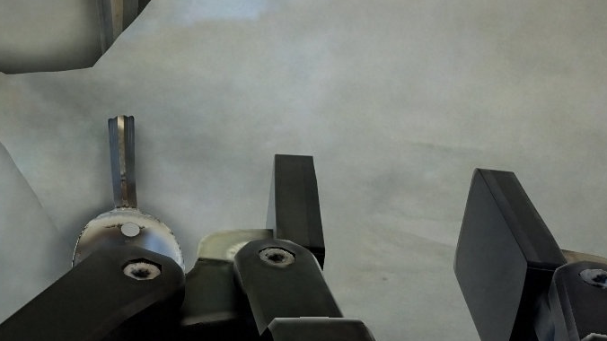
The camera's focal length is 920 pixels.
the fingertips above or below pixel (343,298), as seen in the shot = above
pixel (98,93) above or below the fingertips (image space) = above
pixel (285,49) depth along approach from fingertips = 7 cm
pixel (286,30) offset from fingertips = left 2 cm, up 1 cm and forward 7 cm
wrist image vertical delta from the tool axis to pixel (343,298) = down 8 cm
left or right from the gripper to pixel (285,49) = left
